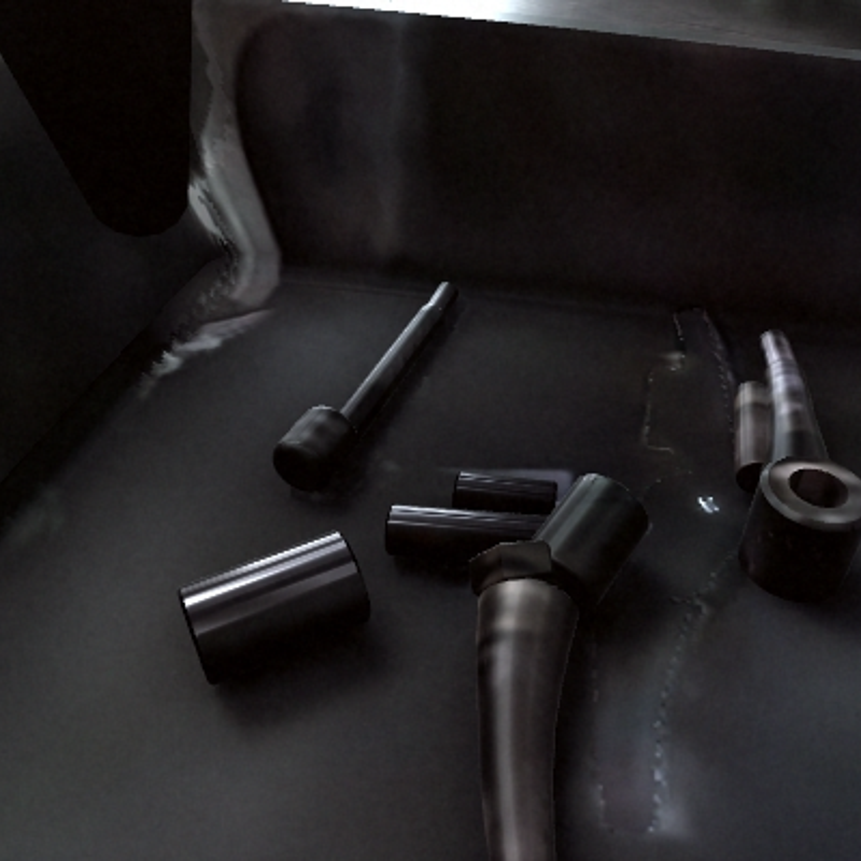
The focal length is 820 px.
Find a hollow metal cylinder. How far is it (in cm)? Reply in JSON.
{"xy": [283, 601], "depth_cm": 12.0}
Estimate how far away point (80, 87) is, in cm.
6.7
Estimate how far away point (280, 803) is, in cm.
11.1
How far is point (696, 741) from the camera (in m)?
0.12
